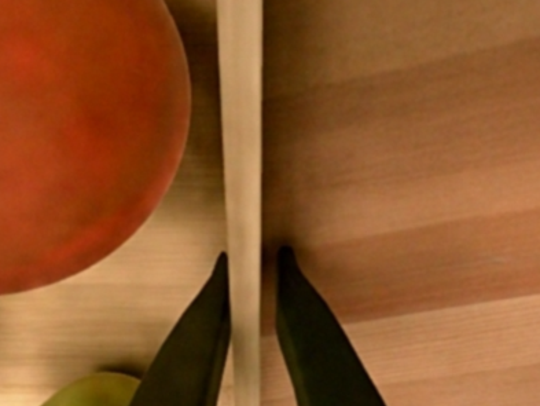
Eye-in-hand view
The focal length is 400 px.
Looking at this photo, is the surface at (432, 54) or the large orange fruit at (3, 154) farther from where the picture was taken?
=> The surface at (432, 54)
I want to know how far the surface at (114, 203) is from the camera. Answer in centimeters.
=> 6.8 cm
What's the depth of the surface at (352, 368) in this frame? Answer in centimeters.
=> 10.3 cm
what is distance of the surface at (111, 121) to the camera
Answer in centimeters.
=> 6.1 cm
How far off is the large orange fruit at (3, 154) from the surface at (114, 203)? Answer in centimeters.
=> 1.9 cm
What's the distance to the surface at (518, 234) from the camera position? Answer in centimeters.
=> 15.0 cm
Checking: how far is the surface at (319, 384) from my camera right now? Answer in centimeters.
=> 9.9 cm
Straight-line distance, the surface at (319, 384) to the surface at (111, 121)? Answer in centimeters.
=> 7.7 cm
